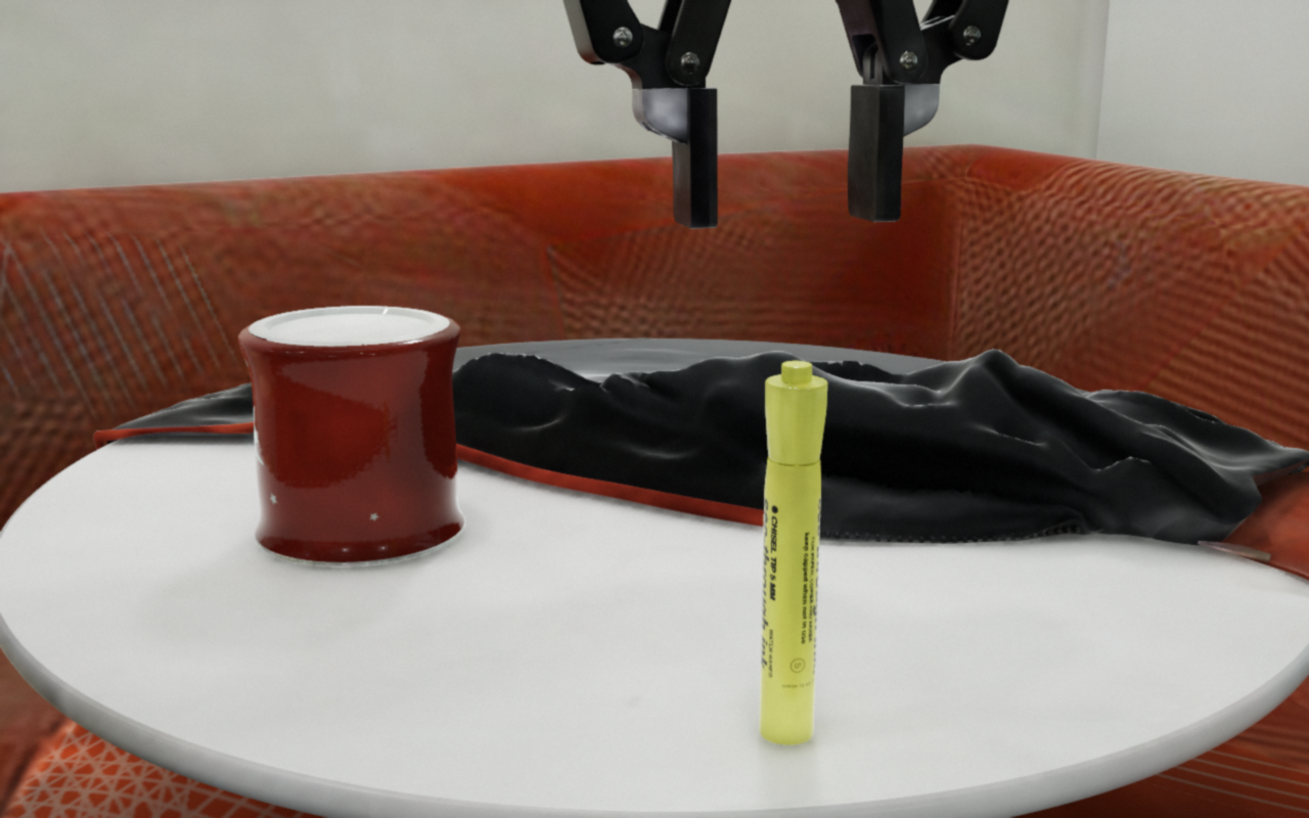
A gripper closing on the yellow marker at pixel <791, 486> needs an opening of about 0.7 in.
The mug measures 3.3 in across.
